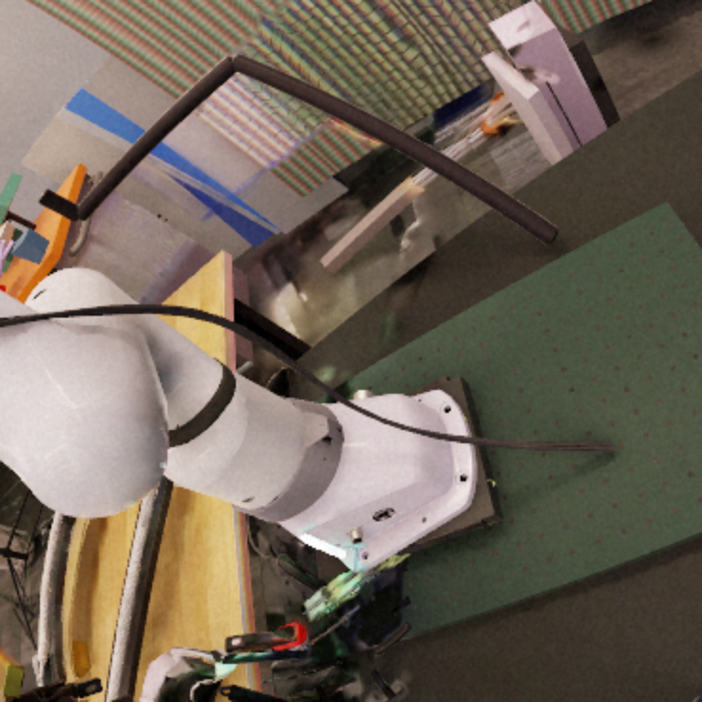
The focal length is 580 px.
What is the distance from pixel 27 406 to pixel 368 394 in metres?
0.366

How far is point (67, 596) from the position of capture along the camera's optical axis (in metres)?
0.949

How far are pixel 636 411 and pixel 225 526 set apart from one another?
595 mm

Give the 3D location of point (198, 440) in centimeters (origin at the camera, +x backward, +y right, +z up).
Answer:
(-45.2, -12.2, -6.9)

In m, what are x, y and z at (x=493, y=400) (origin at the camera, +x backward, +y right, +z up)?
(-0.606, 0.151, -0.049)

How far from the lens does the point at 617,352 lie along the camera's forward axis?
1.766ft

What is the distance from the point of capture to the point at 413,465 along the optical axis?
20.49 inches

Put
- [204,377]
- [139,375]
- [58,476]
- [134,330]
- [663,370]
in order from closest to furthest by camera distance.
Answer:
[58,476]
[139,375]
[134,330]
[204,377]
[663,370]

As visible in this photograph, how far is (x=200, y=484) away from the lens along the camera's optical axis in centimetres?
46.3

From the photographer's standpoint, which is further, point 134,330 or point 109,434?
point 134,330

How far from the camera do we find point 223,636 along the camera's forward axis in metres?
0.728

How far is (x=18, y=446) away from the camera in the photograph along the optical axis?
1.014 ft

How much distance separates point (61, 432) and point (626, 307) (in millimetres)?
516

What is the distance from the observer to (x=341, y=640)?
1.937 ft

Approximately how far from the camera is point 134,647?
2.477ft

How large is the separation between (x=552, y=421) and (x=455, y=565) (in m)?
0.175

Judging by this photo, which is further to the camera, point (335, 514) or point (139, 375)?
point (335, 514)
